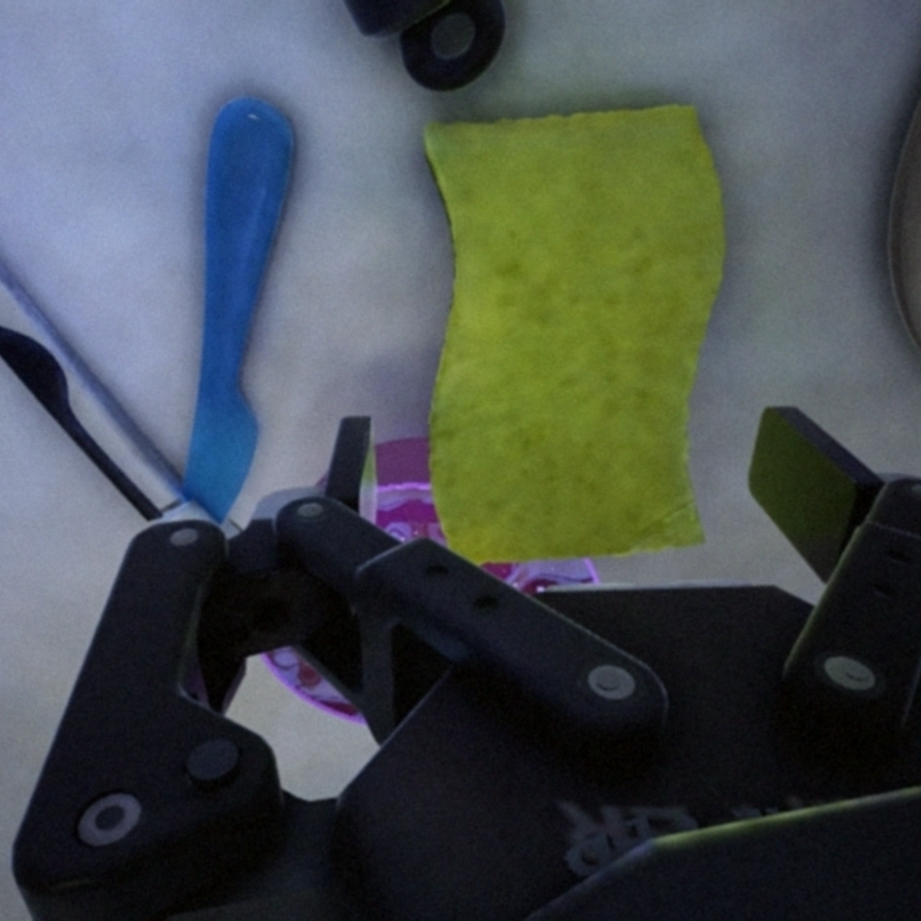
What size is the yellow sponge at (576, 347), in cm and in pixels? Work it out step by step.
Actual size ≈ 11.4 cm
Edges: (573, 115), (580, 559)
Size in the image = √((580 − 573)² + (559 − 115)²) = 444 px
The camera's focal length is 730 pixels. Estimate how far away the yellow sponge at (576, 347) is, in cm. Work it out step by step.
Depth = focal length × actual size / size in the image = 730 × 11.4 / 444 = 18.7 cm
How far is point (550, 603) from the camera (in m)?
0.10
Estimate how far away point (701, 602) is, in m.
0.10
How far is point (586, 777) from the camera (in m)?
0.07
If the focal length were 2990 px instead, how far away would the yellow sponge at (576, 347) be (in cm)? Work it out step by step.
Depth = focal length × actual size / size in the image = 2990 × 11.4 / 444 = 76.8 cm
